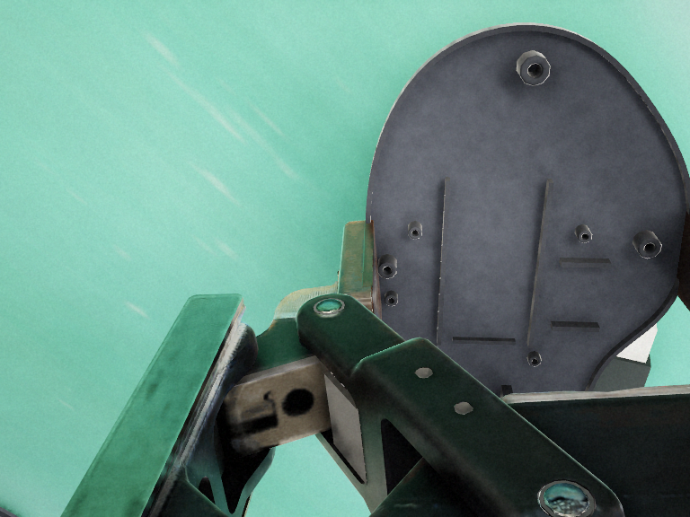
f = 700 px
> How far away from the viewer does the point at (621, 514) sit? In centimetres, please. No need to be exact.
7 centimetres.
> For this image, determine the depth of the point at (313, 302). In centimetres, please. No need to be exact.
12 centimetres.
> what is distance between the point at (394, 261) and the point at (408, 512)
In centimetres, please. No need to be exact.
8 centimetres.
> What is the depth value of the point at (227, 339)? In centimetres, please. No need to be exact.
11 centimetres.
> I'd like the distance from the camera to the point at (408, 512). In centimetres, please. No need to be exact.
8 centimetres.
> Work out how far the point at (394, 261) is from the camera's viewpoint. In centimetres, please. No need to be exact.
16 centimetres.
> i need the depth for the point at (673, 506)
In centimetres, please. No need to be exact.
8 centimetres.
